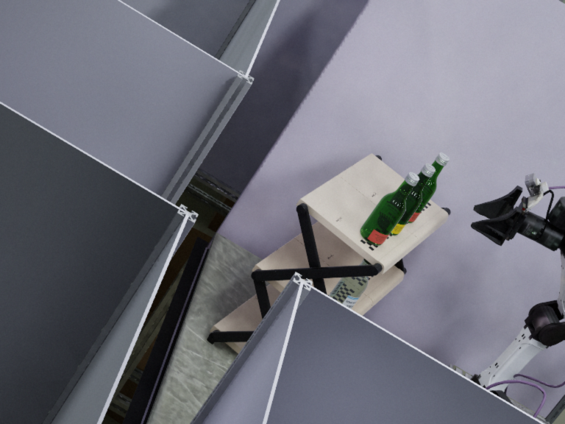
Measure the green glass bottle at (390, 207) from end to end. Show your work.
True span ≈ 16.5 cm
Edges: (367, 241), (408, 184)
Span in the image = √((408 − 367)² + (241 − 184)²) = 70 px
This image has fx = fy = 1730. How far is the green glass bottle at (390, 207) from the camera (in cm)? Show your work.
Distance = focal length × true span ÷ span in the image = 1730 × 16.5 ÷ 70 = 407.8 cm
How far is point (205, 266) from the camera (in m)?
4.354
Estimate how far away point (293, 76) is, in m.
4.600
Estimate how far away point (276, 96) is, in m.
4.632
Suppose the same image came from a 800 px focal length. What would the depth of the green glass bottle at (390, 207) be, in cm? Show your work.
Distance = focal length × true span ÷ span in the image = 800 × 16.5 ÷ 70 = 188.6 cm
